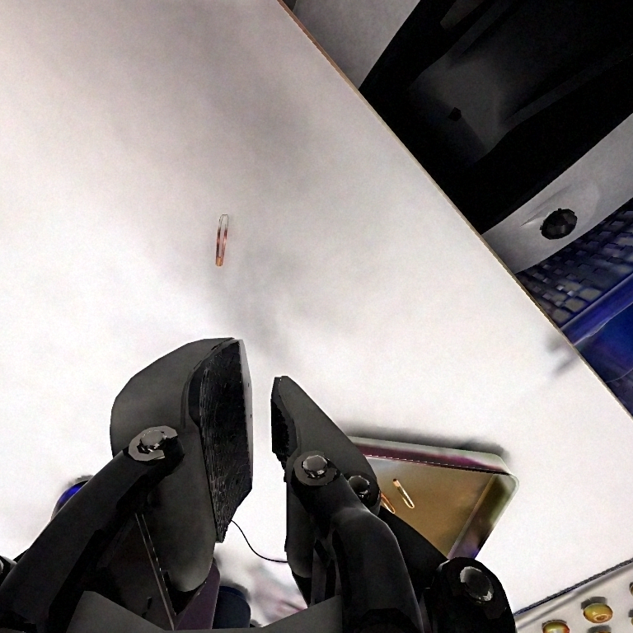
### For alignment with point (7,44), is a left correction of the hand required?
Yes.

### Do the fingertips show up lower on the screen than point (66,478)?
No.

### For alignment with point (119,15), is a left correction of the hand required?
Yes.

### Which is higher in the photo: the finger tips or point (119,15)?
Point (119,15).

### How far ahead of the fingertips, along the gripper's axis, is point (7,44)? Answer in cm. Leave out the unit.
4.4

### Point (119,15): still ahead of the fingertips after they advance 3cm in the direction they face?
Yes.

